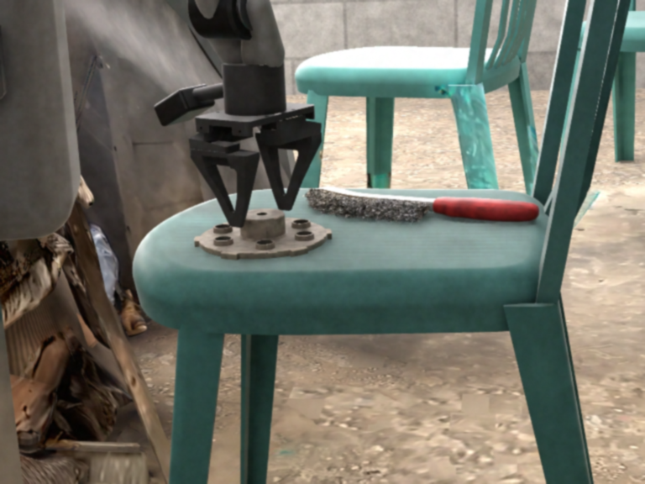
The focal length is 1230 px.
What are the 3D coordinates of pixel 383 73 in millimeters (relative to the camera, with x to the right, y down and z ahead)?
(111, -306, 2226)

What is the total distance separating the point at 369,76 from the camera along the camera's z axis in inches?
87.89

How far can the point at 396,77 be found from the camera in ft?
7.26

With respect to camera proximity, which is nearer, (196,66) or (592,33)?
(592,33)

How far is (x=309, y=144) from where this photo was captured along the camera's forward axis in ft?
3.75

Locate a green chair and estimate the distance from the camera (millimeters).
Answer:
[458,78], 2176 millimeters

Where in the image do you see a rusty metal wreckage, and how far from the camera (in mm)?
[91,274], 1481 mm

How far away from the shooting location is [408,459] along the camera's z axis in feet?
5.23

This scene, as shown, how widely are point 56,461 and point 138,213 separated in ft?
2.29

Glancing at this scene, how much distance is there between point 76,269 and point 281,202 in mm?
564

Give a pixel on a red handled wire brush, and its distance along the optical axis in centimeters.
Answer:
(359,203), 121.3 centimeters

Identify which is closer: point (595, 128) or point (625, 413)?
point (595, 128)

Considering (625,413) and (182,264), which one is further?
(625,413)

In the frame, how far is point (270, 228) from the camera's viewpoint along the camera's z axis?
1.13 m

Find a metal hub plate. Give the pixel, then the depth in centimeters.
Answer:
(268, 226), 113.1 centimeters

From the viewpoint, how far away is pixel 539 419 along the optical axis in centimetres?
105.0

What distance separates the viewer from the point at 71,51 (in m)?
1.97

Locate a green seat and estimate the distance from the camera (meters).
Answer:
(450, 296), 1.031 meters

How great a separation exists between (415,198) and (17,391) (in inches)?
24.59

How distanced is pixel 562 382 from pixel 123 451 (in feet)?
2.27

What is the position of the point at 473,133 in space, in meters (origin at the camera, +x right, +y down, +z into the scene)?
(0.268, -0.193, 2.180)

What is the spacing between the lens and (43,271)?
1.56 meters
